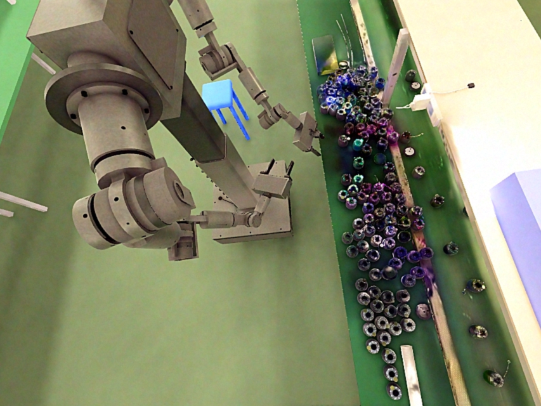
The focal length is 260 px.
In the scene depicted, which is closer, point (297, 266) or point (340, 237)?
point (340, 237)

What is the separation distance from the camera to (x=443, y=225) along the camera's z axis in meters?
1.187

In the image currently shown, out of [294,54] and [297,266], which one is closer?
[297,266]

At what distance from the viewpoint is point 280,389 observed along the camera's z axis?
1.738 m

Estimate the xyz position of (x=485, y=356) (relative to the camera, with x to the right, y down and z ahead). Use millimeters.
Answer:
(841, 598, 993)

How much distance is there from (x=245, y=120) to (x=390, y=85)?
153.2 cm

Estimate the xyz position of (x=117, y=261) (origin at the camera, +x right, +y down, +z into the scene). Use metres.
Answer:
(-1.292, 0.498, 2.313)

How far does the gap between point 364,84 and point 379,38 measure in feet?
1.564

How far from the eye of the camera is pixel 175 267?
2188mm

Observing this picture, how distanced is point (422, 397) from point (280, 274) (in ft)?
3.753

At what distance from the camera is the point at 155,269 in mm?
2215

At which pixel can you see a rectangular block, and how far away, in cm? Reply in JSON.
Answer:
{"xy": [325, 49], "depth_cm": 164.7}

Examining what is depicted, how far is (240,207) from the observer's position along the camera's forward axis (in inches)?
69.21

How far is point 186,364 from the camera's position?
1915 millimetres

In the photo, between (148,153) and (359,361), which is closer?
(148,153)

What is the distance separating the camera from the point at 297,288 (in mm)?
1933

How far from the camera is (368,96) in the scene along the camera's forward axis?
1.445 metres

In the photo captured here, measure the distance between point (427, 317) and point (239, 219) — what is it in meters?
0.871
